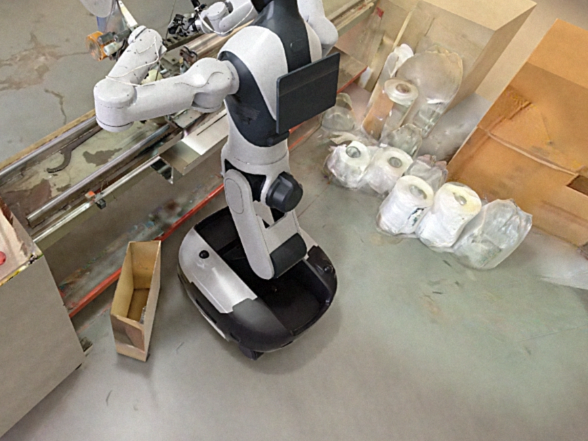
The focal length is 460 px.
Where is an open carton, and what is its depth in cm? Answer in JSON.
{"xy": [146, 269], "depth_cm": 218.7}
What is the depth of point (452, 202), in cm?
253.3
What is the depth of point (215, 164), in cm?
264.3
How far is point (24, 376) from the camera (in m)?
1.705
